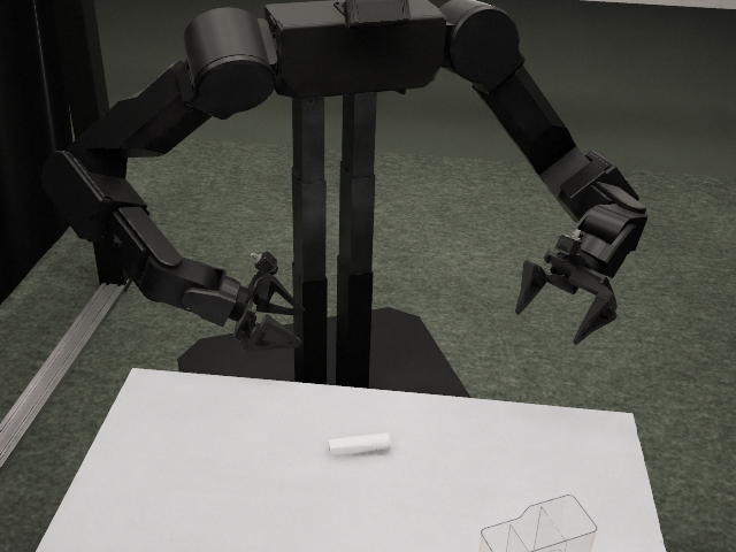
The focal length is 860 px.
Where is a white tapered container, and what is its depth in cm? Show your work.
Position in the image: (337, 444)
Edges: (329, 448), (390, 440)
Span in the image = √((390 − 329)² + (448 − 440)²) = 62 px
True span ≈ 9.0 cm
Distance = focal length × true span / span in the image = 860 × 9.0 / 62 = 124.8 cm
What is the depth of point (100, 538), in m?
1.098
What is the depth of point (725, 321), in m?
2.607
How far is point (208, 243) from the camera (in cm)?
289.5
